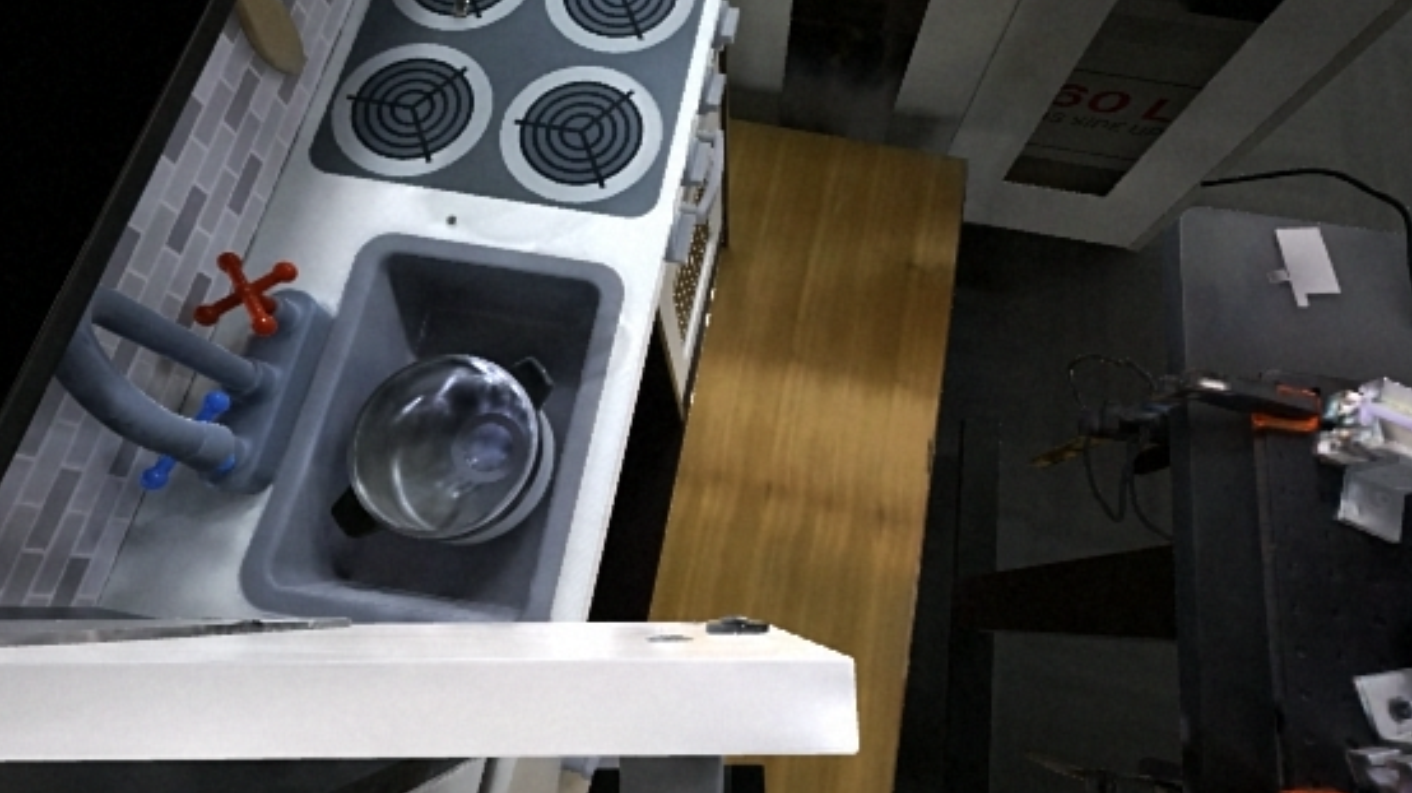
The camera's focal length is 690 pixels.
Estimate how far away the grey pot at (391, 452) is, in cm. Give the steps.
Actual size ≈ 12.4 cm
Opposite edges: (441, 542), (448, 354)
Size in pixels = √((448 − 441)² + (542 − 354)²) = 188 px
Depth = focal length × actual size / size in pixels = 690 × 12.4 / 188 = 45.5 cm
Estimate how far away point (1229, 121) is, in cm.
108.0
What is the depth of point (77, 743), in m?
0.065
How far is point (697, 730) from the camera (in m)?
0.066
